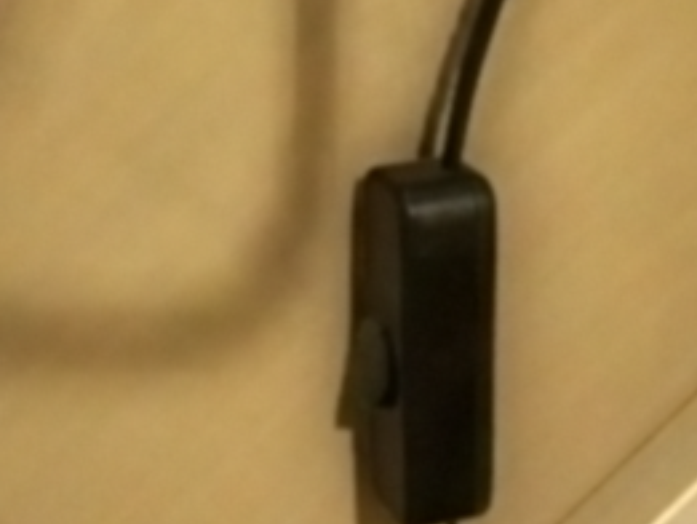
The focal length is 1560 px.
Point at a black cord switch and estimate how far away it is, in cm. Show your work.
Pixel: (449, 455)
Edge pixels: (357, 343), (493, 346)
Size in pixels = √((493 − 357)² + (346 − 343)²) = 136 px
Actual size ≈ 2.2 cm
Distance from the camera = focal length × actual size ÷ size in pixels = 1560 × 2.2 ÷ 136 = 25.2 cm
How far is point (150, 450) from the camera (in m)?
0.245
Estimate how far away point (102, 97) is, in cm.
22.0
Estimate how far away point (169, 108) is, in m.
0.224
